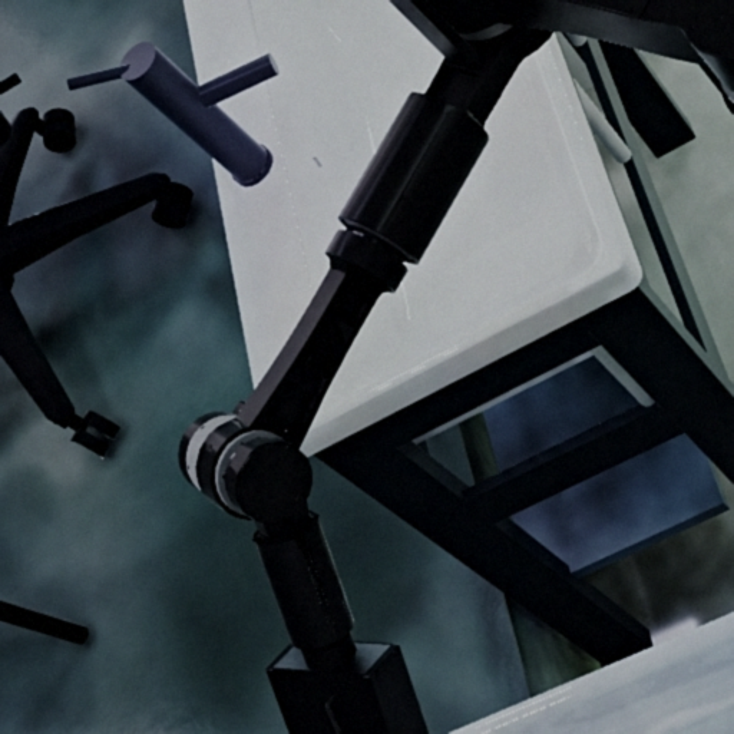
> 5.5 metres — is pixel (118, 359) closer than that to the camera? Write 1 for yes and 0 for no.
1
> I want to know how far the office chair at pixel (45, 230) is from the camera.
2.54 metres
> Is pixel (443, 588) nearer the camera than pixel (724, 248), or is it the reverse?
pixel (443, 588)
